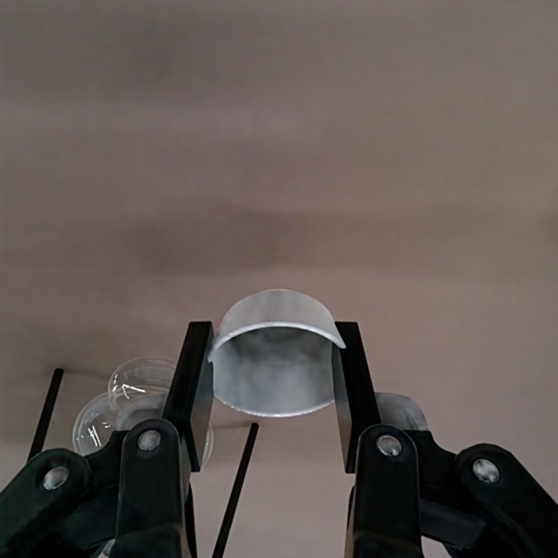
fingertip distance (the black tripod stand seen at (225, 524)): 5.8in
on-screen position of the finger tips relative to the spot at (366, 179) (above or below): below
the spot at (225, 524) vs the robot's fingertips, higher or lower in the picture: lower
